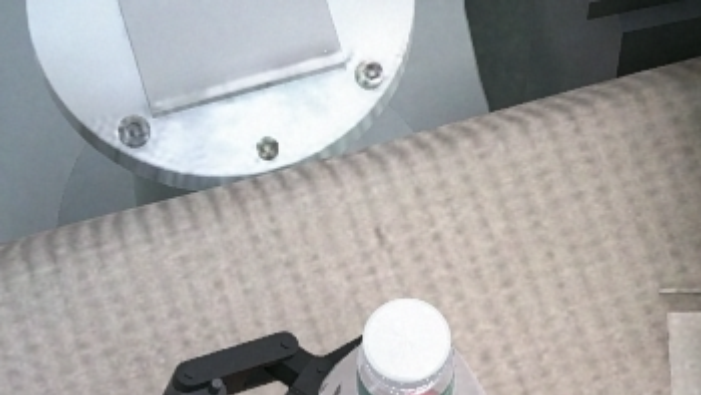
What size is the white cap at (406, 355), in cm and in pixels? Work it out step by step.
Physical size ≈ 3.8 cm
Endpoints: (406, 299), (406, 390)
Apparent size = 390 − 299 = 91 px
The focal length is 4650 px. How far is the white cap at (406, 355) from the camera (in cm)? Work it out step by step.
Depth = focal length × physical size ÷ apparent size = 4650 × 3.8 ÷ 91 = 194.2 cm
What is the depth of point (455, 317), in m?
2.169
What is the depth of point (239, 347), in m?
2.010
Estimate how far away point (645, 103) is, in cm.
220.5
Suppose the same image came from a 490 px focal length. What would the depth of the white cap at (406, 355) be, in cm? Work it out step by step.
Depth = focal length × physical size ÷ apparent size = 490 × 3.8 ÷ 91 = 20.5 cm
